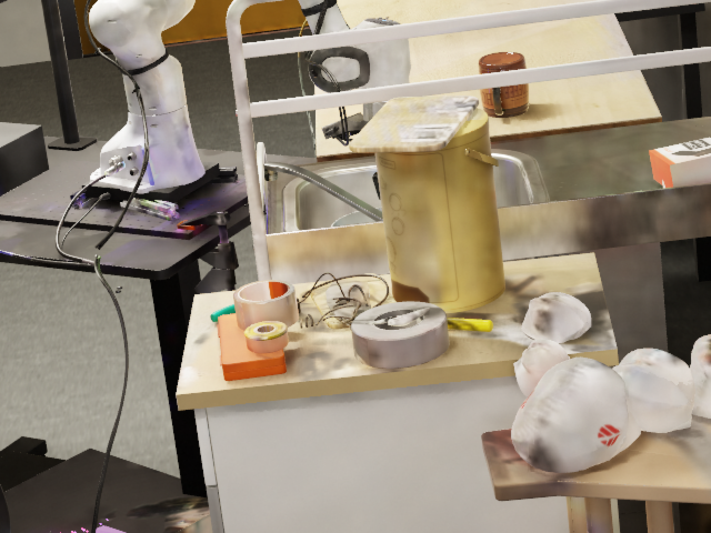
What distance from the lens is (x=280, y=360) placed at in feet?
11.70

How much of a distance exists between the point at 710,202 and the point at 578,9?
40.2 centimetres

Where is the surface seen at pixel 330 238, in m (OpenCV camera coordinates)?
(-0.041, -0.047, 3.969)

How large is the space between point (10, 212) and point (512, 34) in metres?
1.17

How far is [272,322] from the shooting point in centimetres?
362.4

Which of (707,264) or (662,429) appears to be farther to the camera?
(707,264)

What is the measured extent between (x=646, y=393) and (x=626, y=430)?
0.190 feet

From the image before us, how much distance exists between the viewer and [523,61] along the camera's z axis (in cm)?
457.6

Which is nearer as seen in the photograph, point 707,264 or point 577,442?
point 577,442

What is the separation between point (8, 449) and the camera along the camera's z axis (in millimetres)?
5408

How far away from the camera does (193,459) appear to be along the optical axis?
15.633 ft

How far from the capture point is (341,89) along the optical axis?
4.24m

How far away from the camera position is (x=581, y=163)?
4318 millimetres

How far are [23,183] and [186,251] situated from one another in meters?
0.57

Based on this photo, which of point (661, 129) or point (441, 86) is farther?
point (661, 129)

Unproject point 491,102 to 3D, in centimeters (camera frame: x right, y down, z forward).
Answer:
(25.9, -31.1, 458.6)

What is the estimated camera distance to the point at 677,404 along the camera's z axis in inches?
130.93
